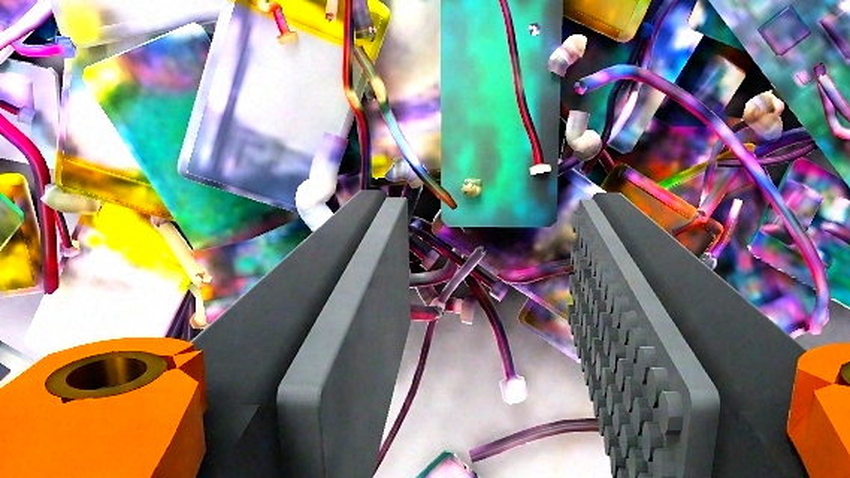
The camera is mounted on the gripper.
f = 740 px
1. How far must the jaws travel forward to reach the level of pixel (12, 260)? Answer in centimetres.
1.7 cm.
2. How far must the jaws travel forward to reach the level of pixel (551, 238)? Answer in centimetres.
0.8 cm.
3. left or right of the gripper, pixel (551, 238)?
Right.
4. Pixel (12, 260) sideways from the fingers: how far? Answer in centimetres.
Left 8.3 cm.
